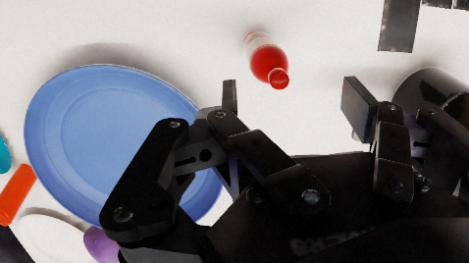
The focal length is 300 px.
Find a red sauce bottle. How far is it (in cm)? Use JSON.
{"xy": [264, 61], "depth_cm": 23.3}
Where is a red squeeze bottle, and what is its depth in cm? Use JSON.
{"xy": [13, 199], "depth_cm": 30.7}
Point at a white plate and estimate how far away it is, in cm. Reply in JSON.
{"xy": [63, 247], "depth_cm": 45.0}
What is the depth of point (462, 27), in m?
0.31
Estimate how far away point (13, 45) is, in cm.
28.1
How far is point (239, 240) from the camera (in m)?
0.07
